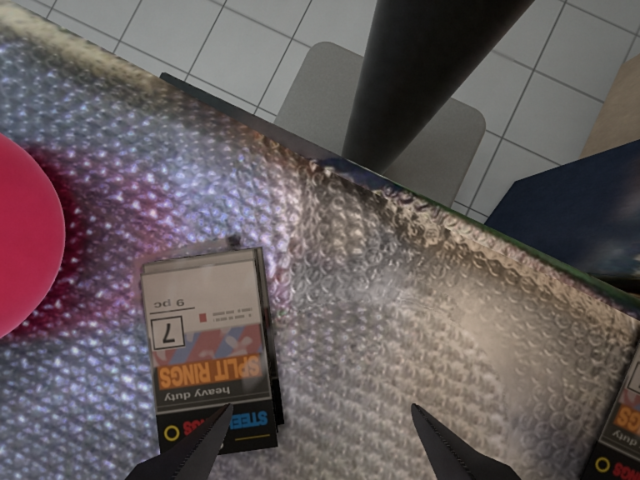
**Estimate the distance between the camera and the spot at pixel (200, 428).**
About 7.5 cm.

**In this picture, how far from the camera is the spot at pixel (203, 52)?**
About 89.4 cm.

**camera to the packet at (274, 373) distance pls**
About 13.5 cm.

**I'd like the distance from the camera to the spot at pixel (168, 297).**
About 12.9 cm.

